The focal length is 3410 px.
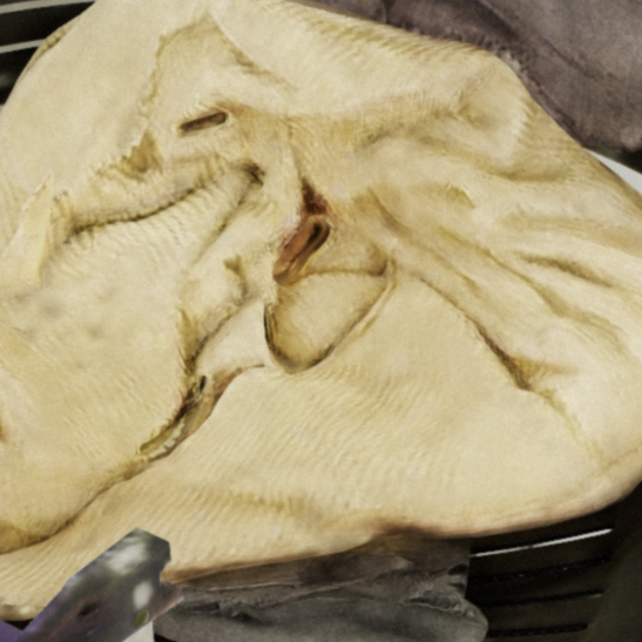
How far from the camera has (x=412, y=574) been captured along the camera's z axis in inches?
64.27

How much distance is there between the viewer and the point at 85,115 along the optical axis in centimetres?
173.0

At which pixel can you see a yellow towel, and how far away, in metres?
[310,236], 1.795 metres

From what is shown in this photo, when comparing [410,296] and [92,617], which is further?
[410,296]

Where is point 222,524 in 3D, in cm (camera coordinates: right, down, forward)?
(-4.7, 9.7, 162.4)

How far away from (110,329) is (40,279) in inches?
2.19

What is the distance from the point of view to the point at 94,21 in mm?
1726

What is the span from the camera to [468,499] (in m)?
1.623

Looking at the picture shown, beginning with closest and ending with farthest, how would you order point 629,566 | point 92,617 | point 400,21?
1. point 92,617
2. point 629,566
3. point 400,21

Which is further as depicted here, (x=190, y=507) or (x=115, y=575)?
(x=190, y=507)

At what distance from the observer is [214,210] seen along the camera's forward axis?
1717mm

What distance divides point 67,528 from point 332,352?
0.540 ft

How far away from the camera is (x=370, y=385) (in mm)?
1680

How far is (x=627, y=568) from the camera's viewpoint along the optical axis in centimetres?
163.0

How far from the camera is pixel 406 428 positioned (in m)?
1.642

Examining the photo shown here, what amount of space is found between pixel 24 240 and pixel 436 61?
8.79 inches

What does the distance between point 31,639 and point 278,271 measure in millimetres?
673

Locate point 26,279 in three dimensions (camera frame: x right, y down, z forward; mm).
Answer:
(-149, -21, 1729)
